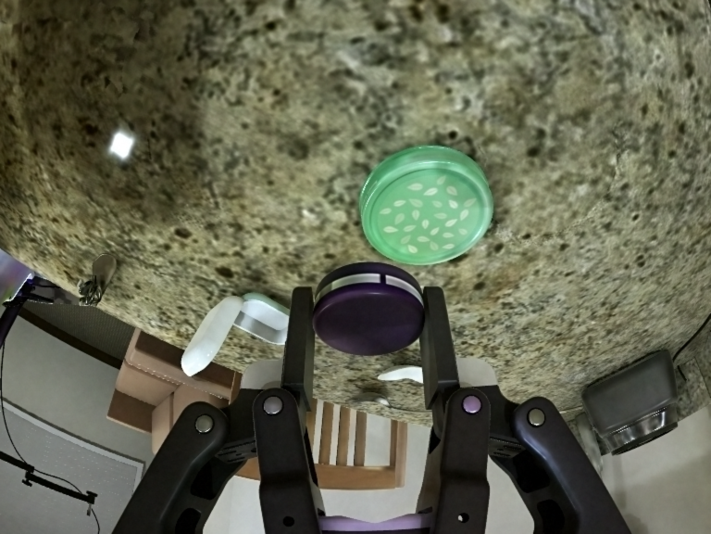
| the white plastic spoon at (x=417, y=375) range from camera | 326 millimeters |
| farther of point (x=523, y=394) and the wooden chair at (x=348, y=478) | the wooden chair at (x=348, y=478) |
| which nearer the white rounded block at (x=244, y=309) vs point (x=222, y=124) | point (x=222, y=124) |
